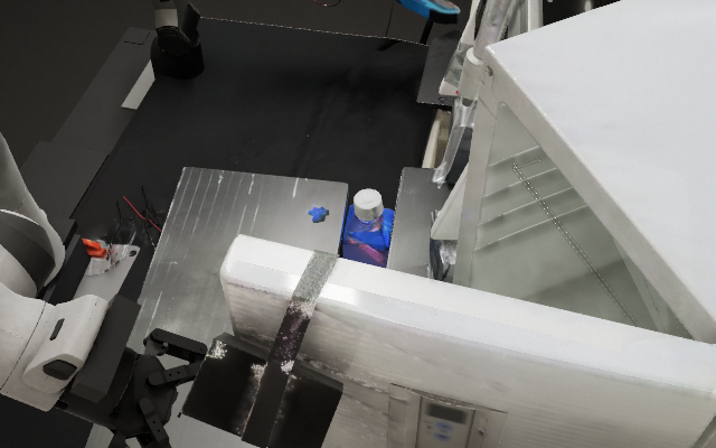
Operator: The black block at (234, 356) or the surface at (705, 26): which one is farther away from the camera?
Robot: The surface at (705, 26) is the farther one.
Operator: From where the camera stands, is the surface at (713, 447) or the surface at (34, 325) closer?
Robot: Should be the surface at (713, 447).
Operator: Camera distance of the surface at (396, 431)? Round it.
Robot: Maybe 67 cm.
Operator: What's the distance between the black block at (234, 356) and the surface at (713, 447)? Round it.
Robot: Best guess: 36 cm.
